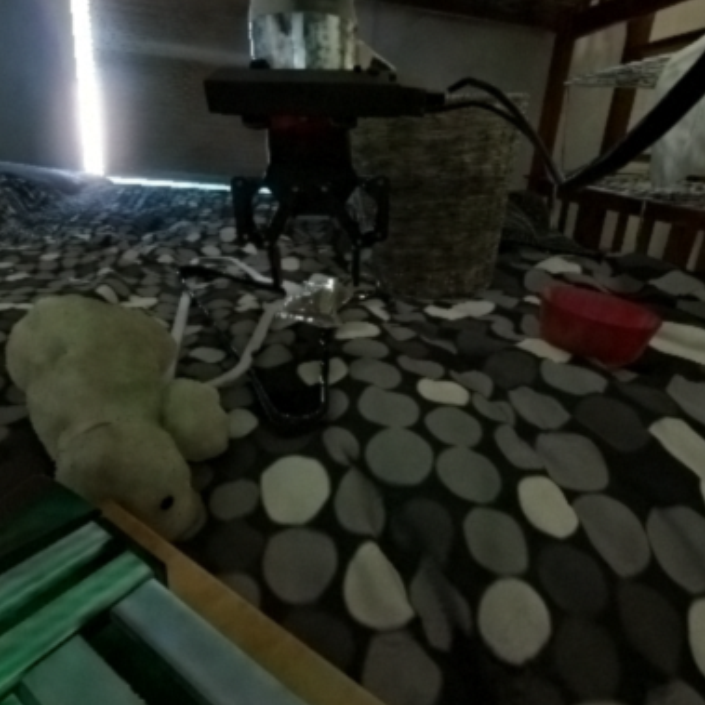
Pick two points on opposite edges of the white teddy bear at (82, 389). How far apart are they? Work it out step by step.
True size: about 13.5 cm
Edges: (5, 349), (213, 457)
Size in the image = sqrt((213 - 5)^2 + (457 - 349)^2) = 234 px
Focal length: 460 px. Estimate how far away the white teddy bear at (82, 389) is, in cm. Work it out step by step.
Distance from the camera = focal length * true size / size in the image = 460 * 13.5 / 234 = 26.5 cm
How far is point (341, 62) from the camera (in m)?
0.360
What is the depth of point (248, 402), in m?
0.350
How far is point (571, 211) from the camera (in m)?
1.961
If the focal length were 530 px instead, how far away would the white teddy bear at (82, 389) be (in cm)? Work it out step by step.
Distance from the camera = focal length * true size / size in the image = 530 * 13.5 / 234 = 30.6 cm
